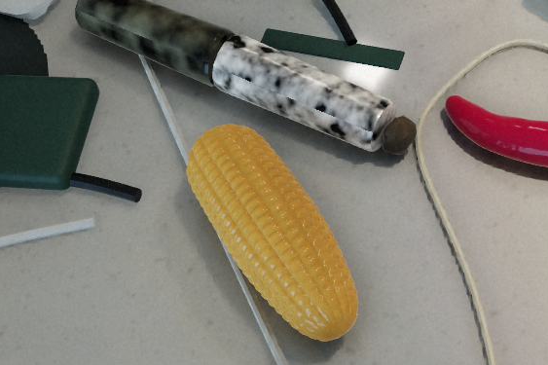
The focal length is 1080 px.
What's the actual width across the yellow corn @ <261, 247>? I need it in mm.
about 42 mm
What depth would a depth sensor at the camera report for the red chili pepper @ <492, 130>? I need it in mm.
about 492 mm
